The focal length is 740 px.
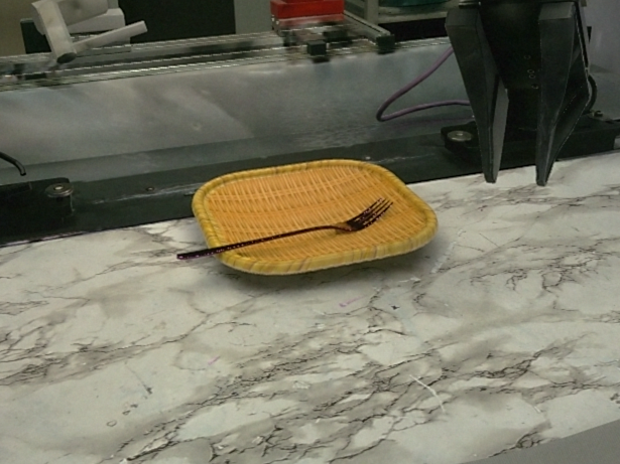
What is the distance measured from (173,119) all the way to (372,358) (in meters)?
0.565

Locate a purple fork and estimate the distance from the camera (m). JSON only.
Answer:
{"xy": [346, 226], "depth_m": 0.662}

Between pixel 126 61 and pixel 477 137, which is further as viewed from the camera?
pixel 126 61

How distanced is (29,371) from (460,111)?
0.661m

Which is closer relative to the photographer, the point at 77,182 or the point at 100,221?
the point at 100,221

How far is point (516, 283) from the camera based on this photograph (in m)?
0.594

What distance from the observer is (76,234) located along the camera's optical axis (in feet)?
2.239

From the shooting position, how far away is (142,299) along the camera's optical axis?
584mm

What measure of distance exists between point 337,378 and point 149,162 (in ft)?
1.433

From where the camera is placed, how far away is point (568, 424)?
450mm

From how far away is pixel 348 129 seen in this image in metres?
0.922

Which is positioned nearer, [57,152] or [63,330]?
[63,330]

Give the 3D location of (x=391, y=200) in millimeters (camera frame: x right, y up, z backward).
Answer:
(76, 29, -695)

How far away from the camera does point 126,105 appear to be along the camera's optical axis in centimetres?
103.3

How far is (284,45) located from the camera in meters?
1.323

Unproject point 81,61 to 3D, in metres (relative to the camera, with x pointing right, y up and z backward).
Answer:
(-0.379, 0.282, -1.217)

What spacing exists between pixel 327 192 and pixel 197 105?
0.369 metres

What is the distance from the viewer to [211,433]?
17.62 inches
